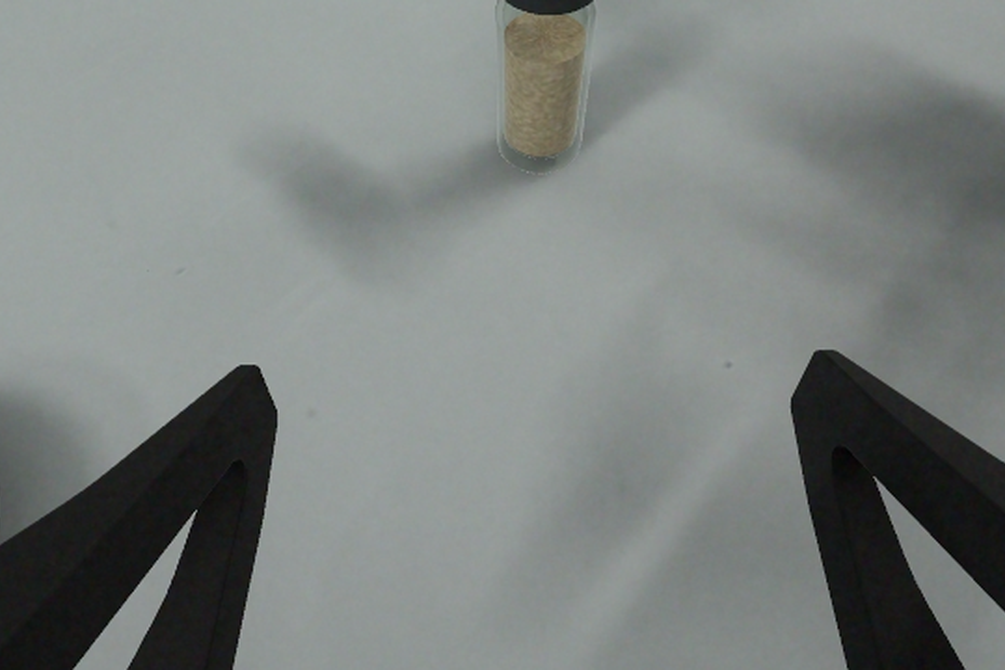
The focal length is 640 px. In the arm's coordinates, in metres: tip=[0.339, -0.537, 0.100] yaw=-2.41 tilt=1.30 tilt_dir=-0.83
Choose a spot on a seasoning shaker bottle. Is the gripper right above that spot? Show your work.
Seasoning shaker bottle: pixel (531, 64)
Going straight down, the gripper lands at: (521, 534)
Error right in the picture ≈ 0.004 m
Error up in the picture ≈ 0.157 m
Picture right, in the arm's axes = (cos(yaw), sin(yaw)) = (cos(-2.41), sin(-2.41)) = (-0.744, -0.668)
Picture up, in the arm's axes = (-sin(yaw), cos(yaw)) = (0.668, -0.744)
Move = error right · picture right + error up · picture up = 0.004 · (-0.744, -0.668) + 0.157 · (0.668, -0.744) = (0.102, -0.119) m
New position = tip + move = (0.339, -0.537) + (0.102, -0.119) = (0.441, -0.656) m
Length of the move = √(0.102² + (-0.119)²) = 0.157 m
Lined up (within 0.02 m)? 0.157 ≥ 0.02, so no
